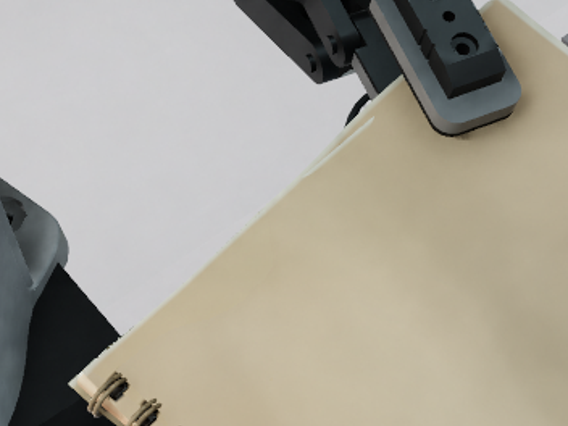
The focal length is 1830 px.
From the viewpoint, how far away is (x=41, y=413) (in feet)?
1.743

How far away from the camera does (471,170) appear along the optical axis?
1.373 feet

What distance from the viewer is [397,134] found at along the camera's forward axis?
16.65 inches

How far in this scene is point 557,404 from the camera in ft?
1.289

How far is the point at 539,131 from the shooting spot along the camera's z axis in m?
0.424

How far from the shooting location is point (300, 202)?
41.2 cm

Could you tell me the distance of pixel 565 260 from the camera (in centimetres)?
40.9

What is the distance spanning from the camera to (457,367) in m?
0.394
